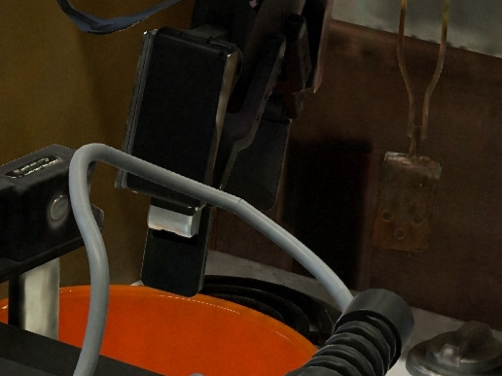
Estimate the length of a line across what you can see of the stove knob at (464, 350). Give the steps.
Real size ~ 2.2 cm
Edges: (455, 330), (474, 372)
Apparent size = sqrt((474 - 455)**2 + (372 - 330)**2) = 46 px
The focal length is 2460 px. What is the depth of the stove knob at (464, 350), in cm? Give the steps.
Distance = focal length * real size / apparent size = 2460 * 2.2 / 46 = 117.7 cm
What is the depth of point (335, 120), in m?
1.222
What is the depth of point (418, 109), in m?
1.197
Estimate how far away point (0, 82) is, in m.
1.088
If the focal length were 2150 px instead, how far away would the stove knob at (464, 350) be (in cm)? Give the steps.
Distance = focal length * real size / apparent size = 2150 * 2.2 / 46 = 102.8 cm
